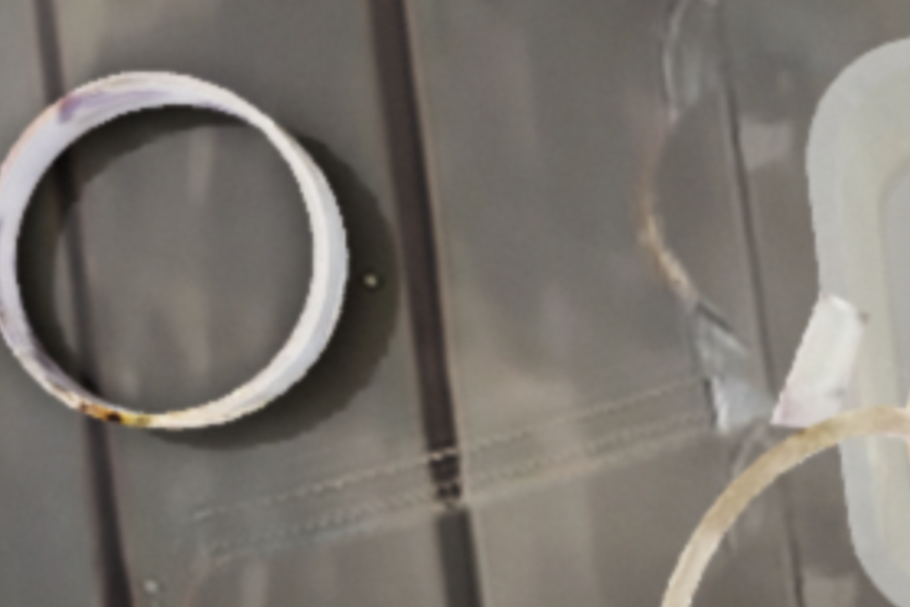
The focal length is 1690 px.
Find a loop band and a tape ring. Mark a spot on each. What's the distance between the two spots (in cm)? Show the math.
Loop band: pixel (836, 331), depth ≈ 22.8 cm
Tape ring: pixel (76, 109), depth ≈ 39.6 cm
Gap in the image plane ≈ 16.1 cm
Depth gap = 39.6 - 22.8 = 16.8 cm
Distance = √(gap in the image plane² + depth gap²) = √(16.1² + 16.8²) = 23.3 cm
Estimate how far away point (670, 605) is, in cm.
22.5
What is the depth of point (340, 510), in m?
0.40
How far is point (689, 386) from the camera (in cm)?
39.2
